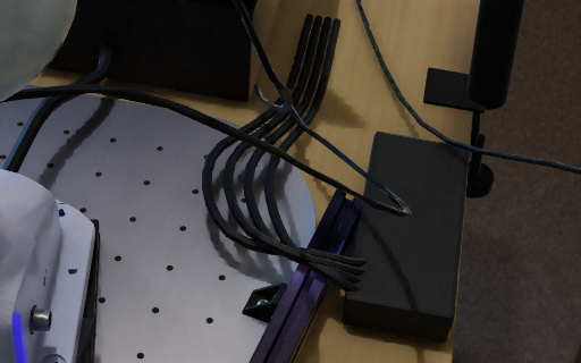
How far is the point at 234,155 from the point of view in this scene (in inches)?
33.04

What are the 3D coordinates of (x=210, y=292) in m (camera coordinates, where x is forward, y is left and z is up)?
(0.788, 0.059, -0.082)

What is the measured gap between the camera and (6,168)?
76.4 cm

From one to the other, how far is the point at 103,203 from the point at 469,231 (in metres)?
1.181

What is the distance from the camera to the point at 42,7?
40.8cm

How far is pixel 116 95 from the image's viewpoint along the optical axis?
54.5 centimetres

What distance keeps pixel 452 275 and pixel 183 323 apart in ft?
0.655

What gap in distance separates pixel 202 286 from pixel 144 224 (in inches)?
3.00

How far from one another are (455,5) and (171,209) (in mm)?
393

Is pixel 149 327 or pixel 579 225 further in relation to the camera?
pixel 579 225

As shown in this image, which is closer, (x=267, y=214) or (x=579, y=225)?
(x=267, y=214)

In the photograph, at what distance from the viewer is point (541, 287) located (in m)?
1.841

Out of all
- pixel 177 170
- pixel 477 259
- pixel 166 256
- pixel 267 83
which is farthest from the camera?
pixel 477 259

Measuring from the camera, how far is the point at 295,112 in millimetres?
881

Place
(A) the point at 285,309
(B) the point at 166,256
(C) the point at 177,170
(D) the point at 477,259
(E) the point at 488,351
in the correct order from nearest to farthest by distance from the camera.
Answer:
(A) the point at 285,309 < (B) the point at 166,256 < (C) the point at 177,170 < (E) the point at 488,351 < (D) the point at 477,259

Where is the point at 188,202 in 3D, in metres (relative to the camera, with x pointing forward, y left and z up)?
(0.847, 0.081, -0.017)

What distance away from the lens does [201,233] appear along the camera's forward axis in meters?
0.826

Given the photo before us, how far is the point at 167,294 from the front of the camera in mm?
784

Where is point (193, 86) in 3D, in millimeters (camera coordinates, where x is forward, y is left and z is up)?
(936, 86, 84)

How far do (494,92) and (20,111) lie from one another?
1.354 feet

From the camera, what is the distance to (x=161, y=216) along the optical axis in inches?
32.90

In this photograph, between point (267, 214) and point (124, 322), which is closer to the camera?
point (124, 322)

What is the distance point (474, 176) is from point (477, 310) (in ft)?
2.648
